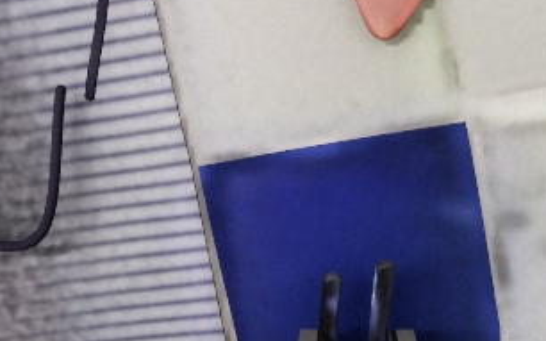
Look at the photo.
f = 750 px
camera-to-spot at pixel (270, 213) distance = 9.1 inches.
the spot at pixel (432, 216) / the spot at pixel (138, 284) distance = 3.7 inches.
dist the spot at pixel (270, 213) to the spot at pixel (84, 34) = 3.0 inches.
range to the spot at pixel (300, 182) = 8.9 inches.
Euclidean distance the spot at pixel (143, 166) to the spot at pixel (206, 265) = 1.4 inches.
